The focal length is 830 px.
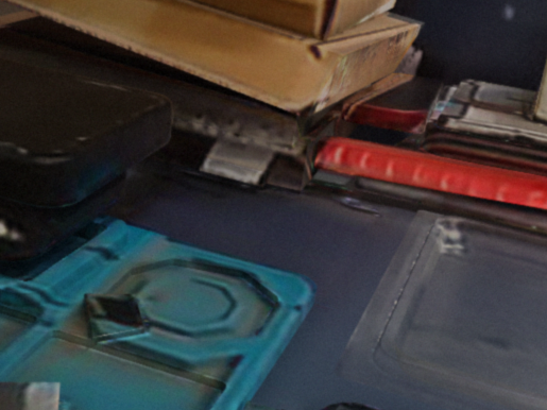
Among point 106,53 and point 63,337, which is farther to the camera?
point 106,53

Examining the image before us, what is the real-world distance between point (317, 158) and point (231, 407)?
126mm

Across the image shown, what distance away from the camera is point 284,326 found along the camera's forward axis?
18.8 cm

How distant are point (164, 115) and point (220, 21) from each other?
0.04m

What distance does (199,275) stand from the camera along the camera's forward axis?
209 mm

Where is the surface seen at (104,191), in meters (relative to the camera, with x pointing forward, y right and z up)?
(0.214, -0.044, 0.003)

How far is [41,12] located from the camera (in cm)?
26.6

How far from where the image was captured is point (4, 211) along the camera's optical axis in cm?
18.2

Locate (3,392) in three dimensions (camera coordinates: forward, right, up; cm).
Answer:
(14.8, -4.9, -3.4)

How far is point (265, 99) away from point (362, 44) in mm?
34

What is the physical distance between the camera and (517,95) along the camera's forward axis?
0.30 metres

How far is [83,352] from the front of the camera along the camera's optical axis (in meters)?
0.17

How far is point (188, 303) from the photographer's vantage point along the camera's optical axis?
0.20m

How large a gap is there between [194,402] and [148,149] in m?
0.08

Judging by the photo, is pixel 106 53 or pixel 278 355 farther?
pixel 106 53

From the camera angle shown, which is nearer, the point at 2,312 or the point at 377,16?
the point at 2,312

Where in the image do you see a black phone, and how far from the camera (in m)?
(95,122), 0.202 m

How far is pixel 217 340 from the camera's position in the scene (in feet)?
0.59
